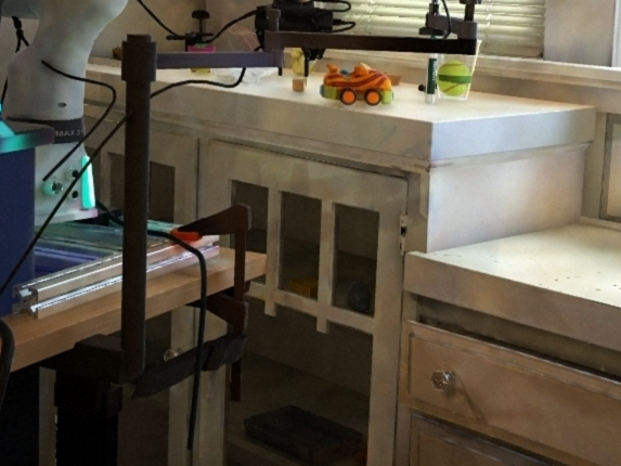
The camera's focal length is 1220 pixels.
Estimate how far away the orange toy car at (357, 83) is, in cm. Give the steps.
True size ≈ 11.7 cm
Edges: (323, 82), (391, 85)
Size in pixels = √((391 − 323)² + (85 − 82)²) = 68 px
Distance from the camera = focal length × true size ÷ size in pixels = 1220 × 11.7 ÷ 68 = 209.9 cm
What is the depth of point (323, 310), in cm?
213.6
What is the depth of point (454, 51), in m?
1.52
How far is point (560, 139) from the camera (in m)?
2.14
